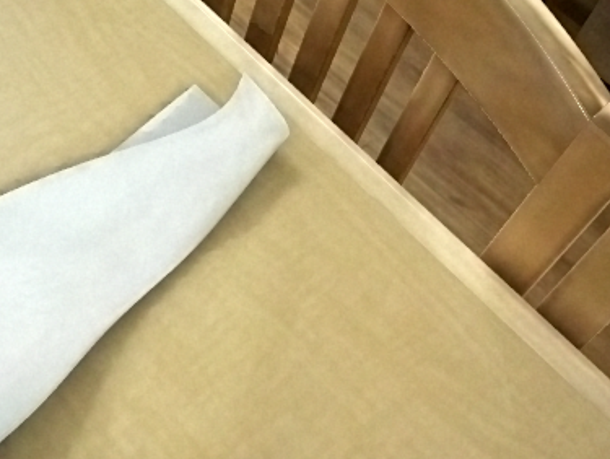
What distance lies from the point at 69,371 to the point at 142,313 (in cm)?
5.6

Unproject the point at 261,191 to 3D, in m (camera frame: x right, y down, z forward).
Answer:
(-0.025, -0.022, 0.527)

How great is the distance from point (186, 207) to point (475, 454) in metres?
0.194

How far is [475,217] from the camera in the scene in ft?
4.938

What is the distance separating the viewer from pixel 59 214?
464 mm

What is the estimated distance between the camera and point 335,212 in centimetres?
53.0

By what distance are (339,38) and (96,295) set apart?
25.2cm

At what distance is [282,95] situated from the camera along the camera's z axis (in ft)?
1.853

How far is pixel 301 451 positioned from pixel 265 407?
0.090 feet

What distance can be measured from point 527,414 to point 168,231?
209mm

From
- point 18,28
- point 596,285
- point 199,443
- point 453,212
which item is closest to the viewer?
point 199,443

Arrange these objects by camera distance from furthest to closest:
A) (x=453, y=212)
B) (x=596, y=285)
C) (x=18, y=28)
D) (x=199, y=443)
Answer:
(x=453, y=212), (x=18, y=28), (x=596, y=285), (x=199, y=443)

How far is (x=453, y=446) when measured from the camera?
18.63 inches

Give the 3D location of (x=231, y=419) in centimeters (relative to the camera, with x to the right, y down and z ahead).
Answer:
(-3.6, 9.3, 45.8)

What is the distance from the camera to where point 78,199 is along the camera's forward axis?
1.531 feet

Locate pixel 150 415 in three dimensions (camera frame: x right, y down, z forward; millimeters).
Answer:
(-75, 90, 451)

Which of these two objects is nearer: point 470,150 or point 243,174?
point 243,174

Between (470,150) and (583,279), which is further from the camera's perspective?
(470,150)

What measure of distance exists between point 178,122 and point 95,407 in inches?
6.83

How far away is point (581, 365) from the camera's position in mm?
511

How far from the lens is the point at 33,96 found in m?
0.530

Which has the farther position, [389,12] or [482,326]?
[389,12]

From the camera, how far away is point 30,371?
0.423m
